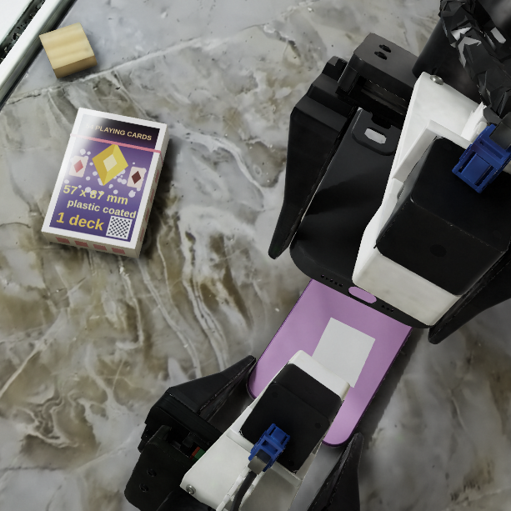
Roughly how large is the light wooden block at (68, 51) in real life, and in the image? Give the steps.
Actual size: about 3.2 cm
Opposite edges: (60, 28), (76, 72)
Size in the image = sqrt((76 - 60)^2 + (72 - 28)^2) = 47 px
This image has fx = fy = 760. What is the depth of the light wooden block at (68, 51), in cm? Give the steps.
Distance = focal length * actual size / size in the image = 760 * 3.2 / 47 = 51.7 cm
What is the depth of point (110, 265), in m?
0.50
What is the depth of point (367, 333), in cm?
48.0
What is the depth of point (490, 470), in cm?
47.2
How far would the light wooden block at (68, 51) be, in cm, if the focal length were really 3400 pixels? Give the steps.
Distance = focal length * actual size / size in the image = 3400 * 3.2 / 47 = 231.5 cm
